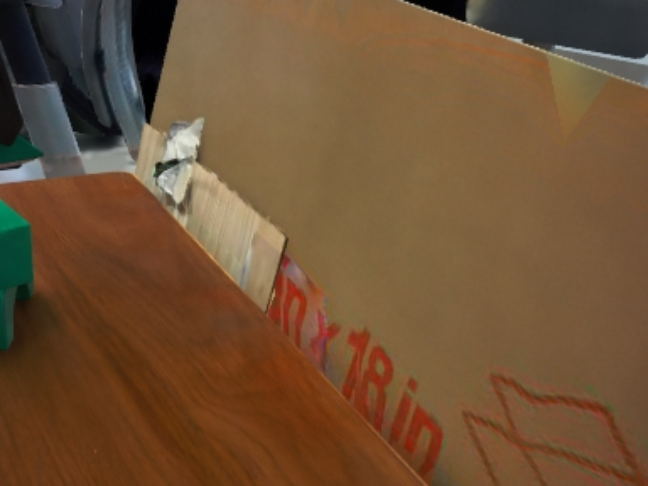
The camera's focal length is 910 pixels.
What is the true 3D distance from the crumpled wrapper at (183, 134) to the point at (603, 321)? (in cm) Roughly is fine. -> 37 centimetres.
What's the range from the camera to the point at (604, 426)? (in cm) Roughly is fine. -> 31 centimetres.
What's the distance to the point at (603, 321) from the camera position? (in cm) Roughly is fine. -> 31 centimetres.
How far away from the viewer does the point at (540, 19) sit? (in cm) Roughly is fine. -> 202 centimetres.
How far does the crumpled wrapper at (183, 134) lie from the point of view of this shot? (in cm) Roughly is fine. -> 61 centimetres.
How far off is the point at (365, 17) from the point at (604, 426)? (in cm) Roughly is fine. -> 23 centimetres.
